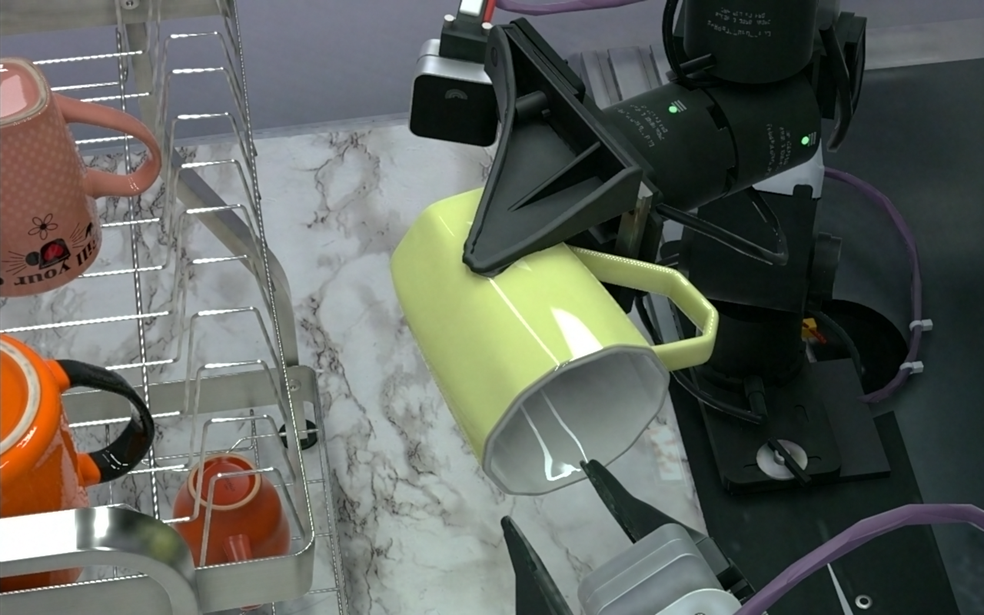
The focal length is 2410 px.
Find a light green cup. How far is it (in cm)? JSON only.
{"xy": [520, 381], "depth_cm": 93.2}
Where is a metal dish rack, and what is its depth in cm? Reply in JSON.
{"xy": [157, 586], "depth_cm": 89.7}
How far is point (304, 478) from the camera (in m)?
0.924
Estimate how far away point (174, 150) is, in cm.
125.0
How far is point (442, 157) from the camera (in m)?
1.596
